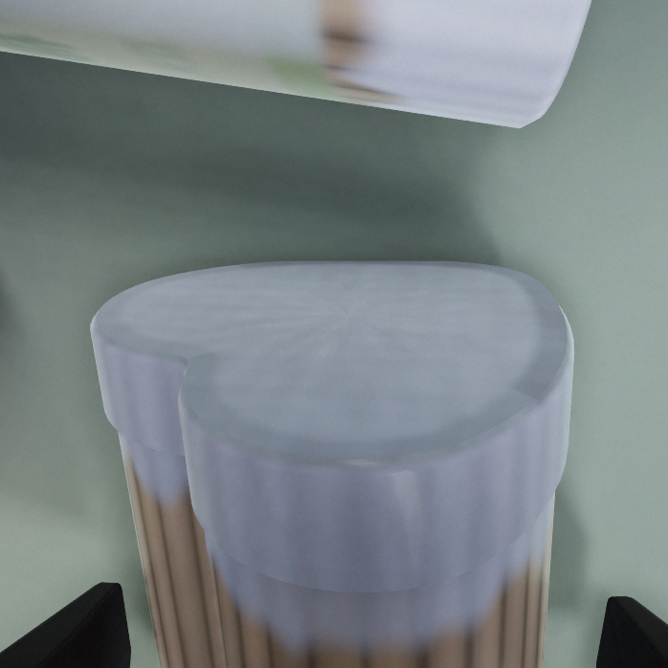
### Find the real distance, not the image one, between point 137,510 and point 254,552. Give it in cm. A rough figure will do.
About 3 cm apart.

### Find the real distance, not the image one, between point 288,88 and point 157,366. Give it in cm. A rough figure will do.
About 3 cm apart.

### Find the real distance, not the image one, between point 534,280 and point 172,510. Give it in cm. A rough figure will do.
About 5 cm apart.

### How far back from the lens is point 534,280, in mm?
87 mm, roughly.

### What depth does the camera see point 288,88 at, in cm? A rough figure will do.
Roughly 6 cm.

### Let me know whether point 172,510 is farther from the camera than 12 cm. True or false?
false

